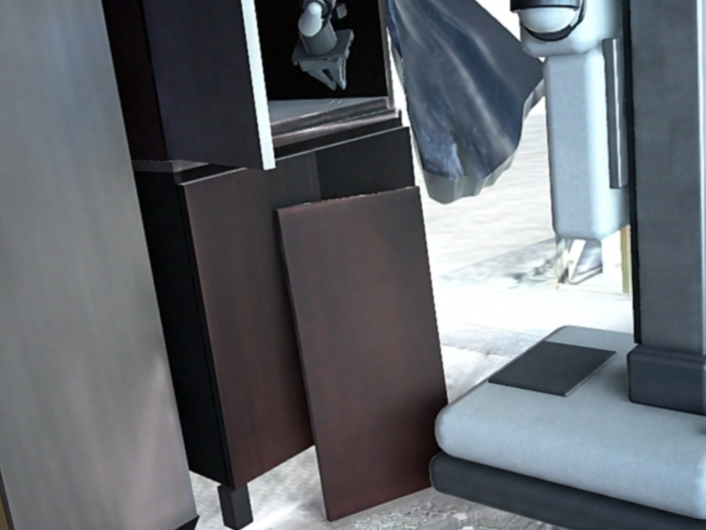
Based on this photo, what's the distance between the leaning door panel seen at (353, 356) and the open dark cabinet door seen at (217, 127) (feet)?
1.7 feet
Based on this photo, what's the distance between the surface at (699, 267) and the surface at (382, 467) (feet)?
2.1 feet
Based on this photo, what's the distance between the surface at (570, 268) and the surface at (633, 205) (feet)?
5.6 feet
